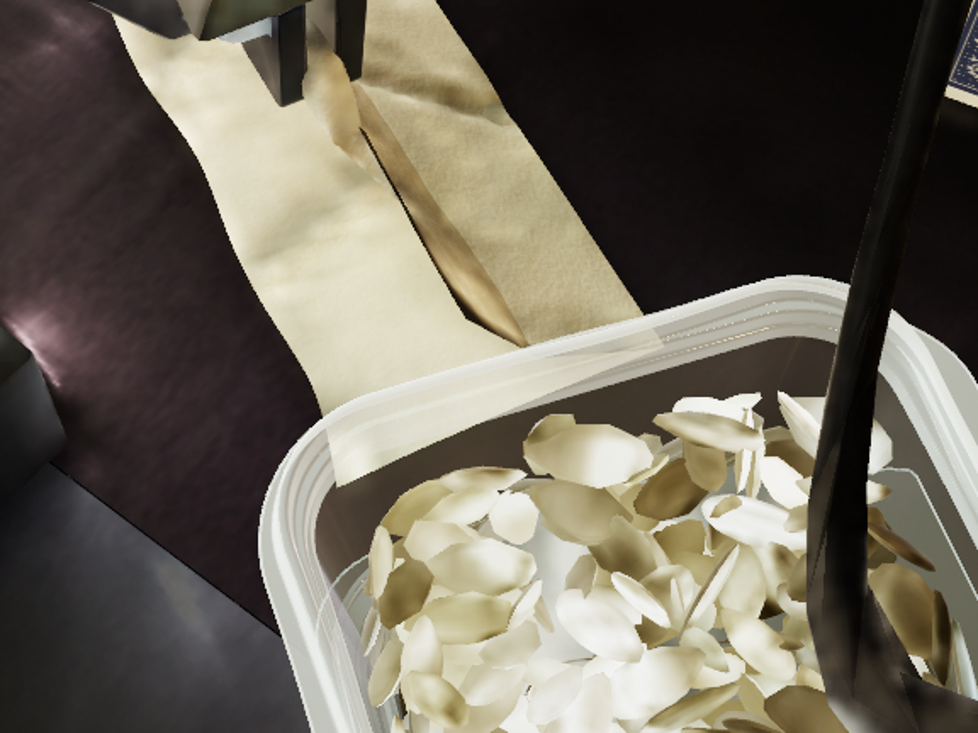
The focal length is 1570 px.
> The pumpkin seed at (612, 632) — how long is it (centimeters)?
1.9
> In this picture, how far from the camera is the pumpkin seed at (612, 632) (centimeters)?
29.5
